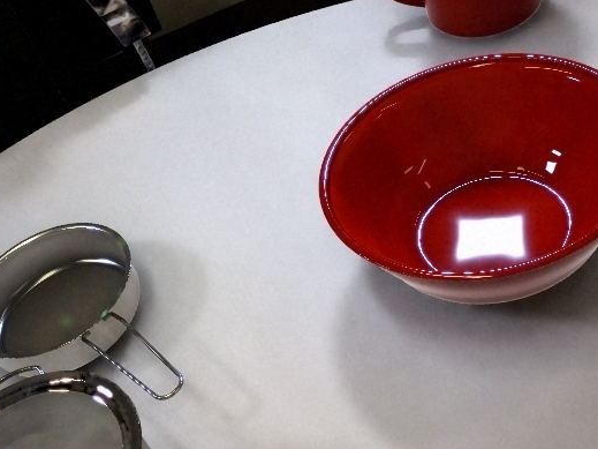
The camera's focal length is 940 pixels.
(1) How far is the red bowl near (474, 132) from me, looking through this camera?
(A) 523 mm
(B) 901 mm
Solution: (A)
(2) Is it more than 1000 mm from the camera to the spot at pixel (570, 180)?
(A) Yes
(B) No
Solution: (B)
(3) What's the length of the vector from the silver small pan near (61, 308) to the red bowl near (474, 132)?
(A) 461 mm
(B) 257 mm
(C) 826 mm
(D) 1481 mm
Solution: (B)
